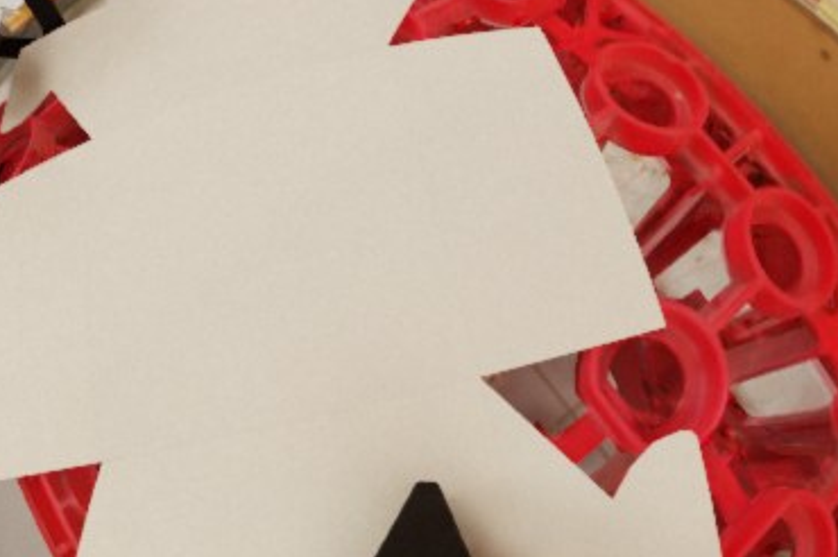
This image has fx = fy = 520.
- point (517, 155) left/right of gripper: Right
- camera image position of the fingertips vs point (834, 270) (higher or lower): Lower
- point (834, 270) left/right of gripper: Right
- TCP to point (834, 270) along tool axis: 5.1 centimetres
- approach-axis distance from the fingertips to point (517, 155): 6.5 centimetres
